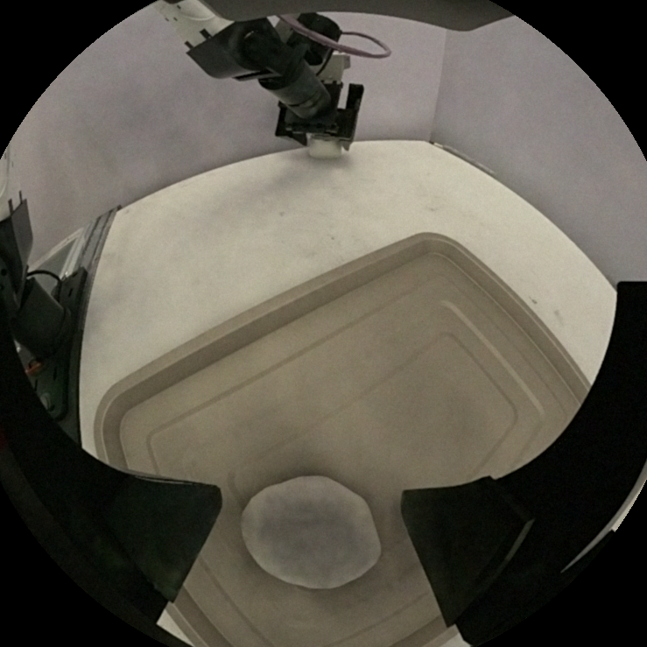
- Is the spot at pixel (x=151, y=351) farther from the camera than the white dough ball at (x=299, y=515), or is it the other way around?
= spot at pixel (x=151, y=351)
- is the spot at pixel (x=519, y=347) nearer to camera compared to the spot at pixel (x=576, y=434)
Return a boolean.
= false
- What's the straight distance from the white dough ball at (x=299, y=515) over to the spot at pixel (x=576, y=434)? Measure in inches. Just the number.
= 3.8
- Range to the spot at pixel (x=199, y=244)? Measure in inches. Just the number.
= 8.9
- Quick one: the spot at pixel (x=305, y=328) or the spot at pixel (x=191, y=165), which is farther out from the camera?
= spot at pixel (x=191, y=165)
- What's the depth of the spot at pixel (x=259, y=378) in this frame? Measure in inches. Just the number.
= 5.8
